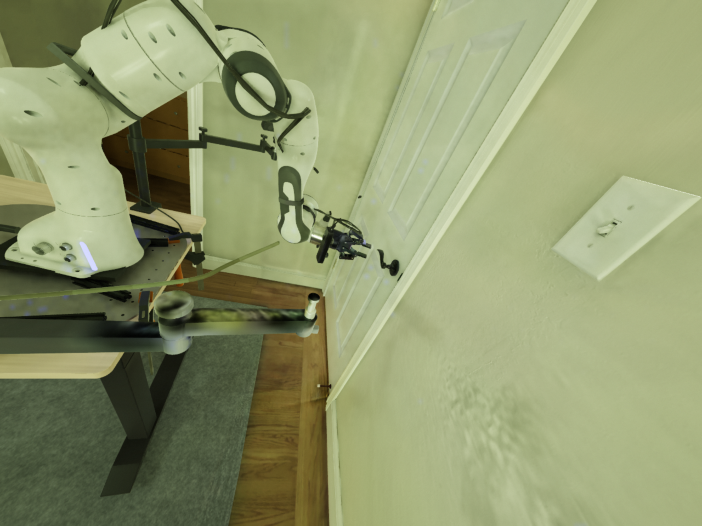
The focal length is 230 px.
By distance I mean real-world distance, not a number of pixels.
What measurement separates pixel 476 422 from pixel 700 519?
253mm

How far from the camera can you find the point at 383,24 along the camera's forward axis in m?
1.083

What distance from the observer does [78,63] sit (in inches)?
15.73

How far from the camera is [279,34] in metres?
1.061

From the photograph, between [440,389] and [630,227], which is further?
[440,389]

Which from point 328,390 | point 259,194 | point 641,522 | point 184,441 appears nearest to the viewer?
point 641,522

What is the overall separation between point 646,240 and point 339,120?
1.332m

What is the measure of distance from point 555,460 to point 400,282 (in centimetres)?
54.1

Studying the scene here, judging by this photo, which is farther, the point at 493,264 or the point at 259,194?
the point at 259,194

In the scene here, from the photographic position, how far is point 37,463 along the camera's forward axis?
31.76 inches

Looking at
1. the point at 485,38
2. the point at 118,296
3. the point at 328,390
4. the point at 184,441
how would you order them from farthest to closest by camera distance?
1. the point at 328,390
2. the point at 184,441
3. the point at 485,38
4. the point at 118,296

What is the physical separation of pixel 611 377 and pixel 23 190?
4.706 feet

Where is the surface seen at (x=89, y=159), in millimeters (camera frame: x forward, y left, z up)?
(427, 480, 190)

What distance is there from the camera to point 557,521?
1.022ft

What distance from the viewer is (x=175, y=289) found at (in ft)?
5.035

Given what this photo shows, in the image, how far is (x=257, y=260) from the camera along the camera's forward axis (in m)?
1.773

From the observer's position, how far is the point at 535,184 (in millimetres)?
435

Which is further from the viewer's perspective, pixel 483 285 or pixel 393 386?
pixel 393 386

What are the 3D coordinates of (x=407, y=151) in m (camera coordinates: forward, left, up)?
(0.999, -0.242, 0.480)

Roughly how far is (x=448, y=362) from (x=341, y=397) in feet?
2.501

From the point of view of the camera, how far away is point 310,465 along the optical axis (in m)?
1.060

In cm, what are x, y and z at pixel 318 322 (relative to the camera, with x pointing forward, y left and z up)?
(172.1, 24.2, -44.5)

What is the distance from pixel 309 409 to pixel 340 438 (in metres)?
0.279
